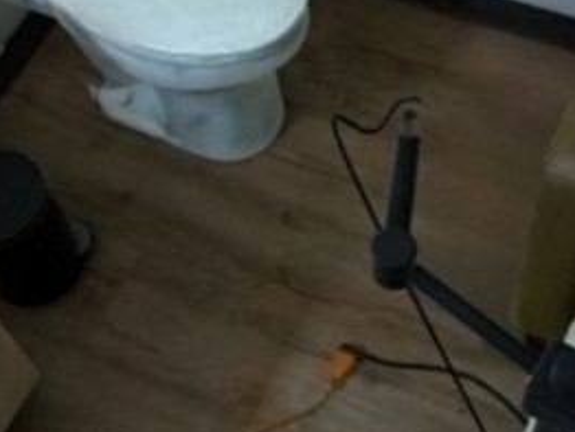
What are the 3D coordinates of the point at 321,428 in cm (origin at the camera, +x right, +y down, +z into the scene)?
(6.1, 39.8, 202.9)

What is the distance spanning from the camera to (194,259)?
2.23 metres

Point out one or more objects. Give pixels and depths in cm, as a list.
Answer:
- black pedal bin (3, 229): 196.5 cm

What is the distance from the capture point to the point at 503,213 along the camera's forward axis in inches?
87.16

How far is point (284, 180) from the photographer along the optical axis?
2.30 meters

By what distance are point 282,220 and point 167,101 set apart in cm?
35.1

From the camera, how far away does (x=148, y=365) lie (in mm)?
2120

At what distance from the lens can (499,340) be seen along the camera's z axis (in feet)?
2.96

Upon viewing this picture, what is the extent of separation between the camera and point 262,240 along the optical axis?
2234mm

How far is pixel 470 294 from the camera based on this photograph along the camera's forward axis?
84.02 inches

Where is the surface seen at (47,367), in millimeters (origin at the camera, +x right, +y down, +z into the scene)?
(-488, 307, 2136)

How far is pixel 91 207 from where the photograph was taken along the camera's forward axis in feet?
7.58
